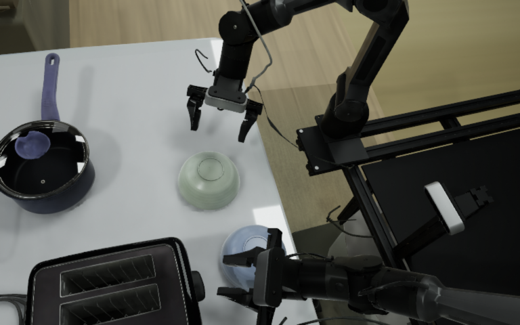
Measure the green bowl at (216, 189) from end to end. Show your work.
Real span: about 12.6 cm
Edge pixels: (178, 180), (239, 180)
Span in the image = 239 - 178 = 61 px
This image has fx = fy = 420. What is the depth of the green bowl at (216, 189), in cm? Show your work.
Depth = focal length * real span / span in the image = 420 * 12.6 / 61 = 86.8 cm
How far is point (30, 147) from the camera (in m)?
0.75
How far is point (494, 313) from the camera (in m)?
0.46
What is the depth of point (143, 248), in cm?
63.7
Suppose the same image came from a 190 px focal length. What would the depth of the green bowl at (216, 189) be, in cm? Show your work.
Depth = focal length * real span / span in the image = 190 * 12.6 / 61 = 39.2 cm
